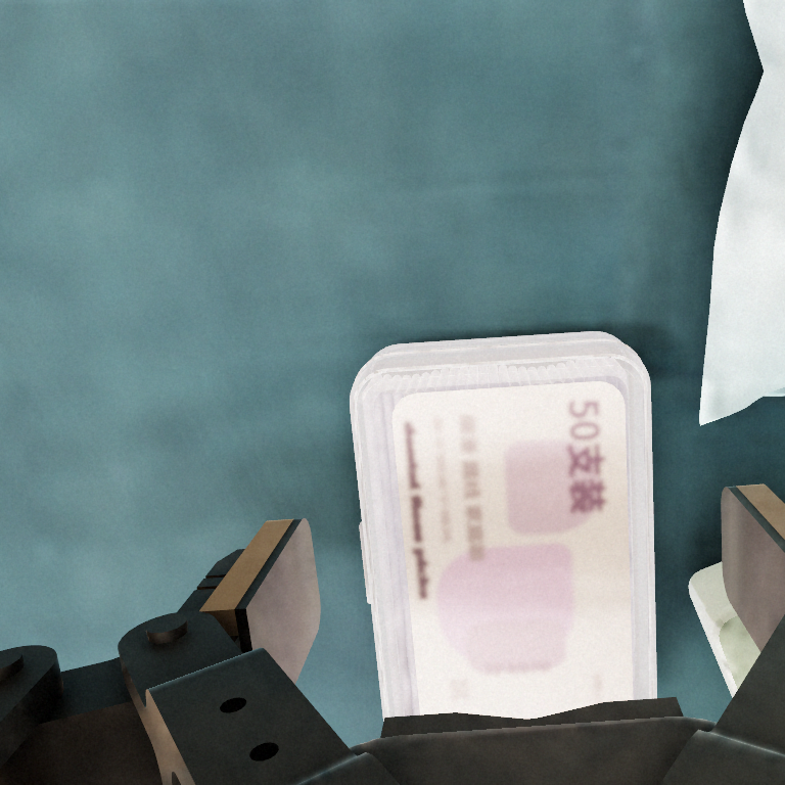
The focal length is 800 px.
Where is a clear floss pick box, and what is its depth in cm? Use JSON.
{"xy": [495, 433], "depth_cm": 15.1}
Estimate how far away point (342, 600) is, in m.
0.186
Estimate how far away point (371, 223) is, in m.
0.167
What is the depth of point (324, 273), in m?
0.169
